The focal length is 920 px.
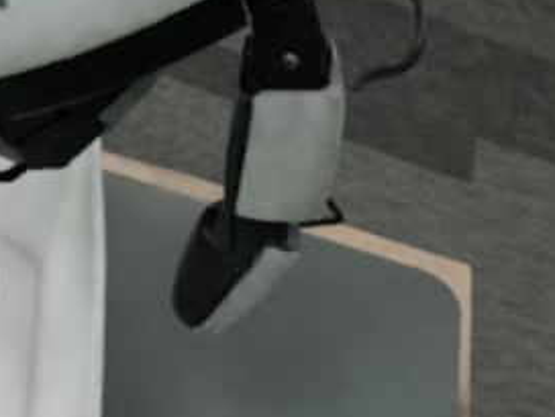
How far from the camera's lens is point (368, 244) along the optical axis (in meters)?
0.508

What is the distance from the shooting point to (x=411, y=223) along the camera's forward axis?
1.856 m

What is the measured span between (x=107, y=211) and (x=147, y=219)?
20mm

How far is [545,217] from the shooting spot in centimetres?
200.2

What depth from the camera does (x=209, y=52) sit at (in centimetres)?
216.1

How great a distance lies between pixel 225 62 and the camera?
84.47 inches

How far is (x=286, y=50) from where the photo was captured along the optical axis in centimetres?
22.6

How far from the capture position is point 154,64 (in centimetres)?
21.1

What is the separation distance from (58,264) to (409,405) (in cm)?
16.9

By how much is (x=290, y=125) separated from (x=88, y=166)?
14.0 cm

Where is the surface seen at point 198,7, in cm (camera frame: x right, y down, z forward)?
(-1.7, -4.3, 20.3)

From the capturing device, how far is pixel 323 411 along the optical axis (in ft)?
1.331

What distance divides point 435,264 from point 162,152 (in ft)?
4.464

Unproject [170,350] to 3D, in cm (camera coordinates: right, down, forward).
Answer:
(-4.6, 6.3, 41.2)

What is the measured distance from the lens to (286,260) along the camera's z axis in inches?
10.42

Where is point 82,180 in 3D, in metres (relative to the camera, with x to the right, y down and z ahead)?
(-0.073, -0.010, 0.361)
